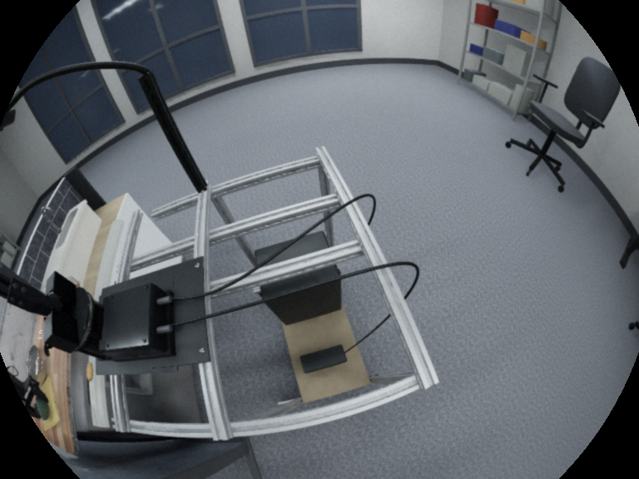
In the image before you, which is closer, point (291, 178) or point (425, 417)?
point (425, 417)

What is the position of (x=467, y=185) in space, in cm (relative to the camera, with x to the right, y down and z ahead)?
(88.8, -32.3, 118.6)

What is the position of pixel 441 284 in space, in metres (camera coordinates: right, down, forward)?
(0.513, 0.191, 0.879)

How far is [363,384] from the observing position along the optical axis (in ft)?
2.070

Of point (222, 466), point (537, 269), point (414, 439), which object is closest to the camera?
point (222, 466)

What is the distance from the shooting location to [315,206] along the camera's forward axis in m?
0.395

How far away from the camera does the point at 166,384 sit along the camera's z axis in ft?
1.801

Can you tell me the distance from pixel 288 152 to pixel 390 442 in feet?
5.383

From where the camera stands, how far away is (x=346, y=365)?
2.207 feet

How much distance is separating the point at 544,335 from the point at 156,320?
1.357 m

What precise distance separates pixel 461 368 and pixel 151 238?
1347 mm

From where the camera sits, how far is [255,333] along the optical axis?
84.2 centimetres

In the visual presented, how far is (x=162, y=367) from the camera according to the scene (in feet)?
0.768

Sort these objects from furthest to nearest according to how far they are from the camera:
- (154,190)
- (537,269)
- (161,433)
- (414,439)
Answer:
1. (154,190)
2. (537,269)
3. (414,439)
4. (161,433)

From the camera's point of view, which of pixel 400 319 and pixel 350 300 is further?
pixel 350 300

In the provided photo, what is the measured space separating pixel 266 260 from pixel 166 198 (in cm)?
152.4

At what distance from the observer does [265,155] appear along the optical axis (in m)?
1.485

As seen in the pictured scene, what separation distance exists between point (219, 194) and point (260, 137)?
54.64 inches

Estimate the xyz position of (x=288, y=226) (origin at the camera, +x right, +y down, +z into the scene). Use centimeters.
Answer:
(-15.1, -6.2, 112.1)

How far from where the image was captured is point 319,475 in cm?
51.1

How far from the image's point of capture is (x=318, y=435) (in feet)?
1.989

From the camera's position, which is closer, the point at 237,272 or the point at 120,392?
the point at 120,392

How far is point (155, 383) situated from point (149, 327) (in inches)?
21.09
